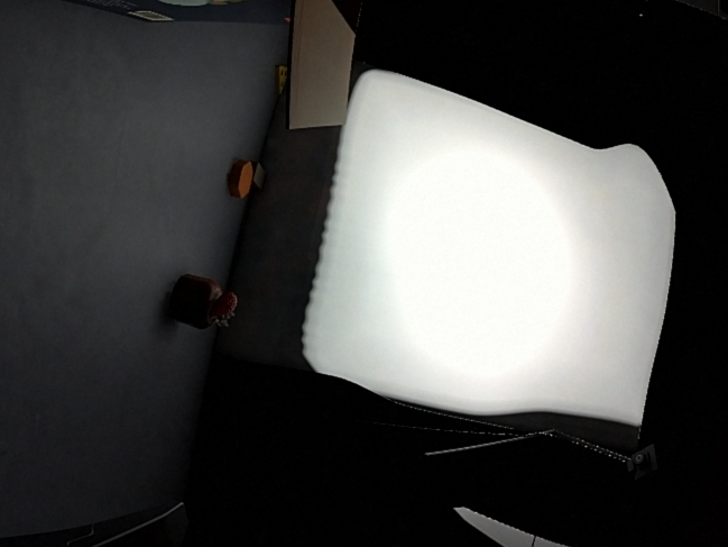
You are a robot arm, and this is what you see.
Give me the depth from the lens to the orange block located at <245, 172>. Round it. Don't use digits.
Fifty centimetres
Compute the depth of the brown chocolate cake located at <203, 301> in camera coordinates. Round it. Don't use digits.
Forty centimetres
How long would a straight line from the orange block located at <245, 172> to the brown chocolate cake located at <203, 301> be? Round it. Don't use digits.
Nineteen centimetres
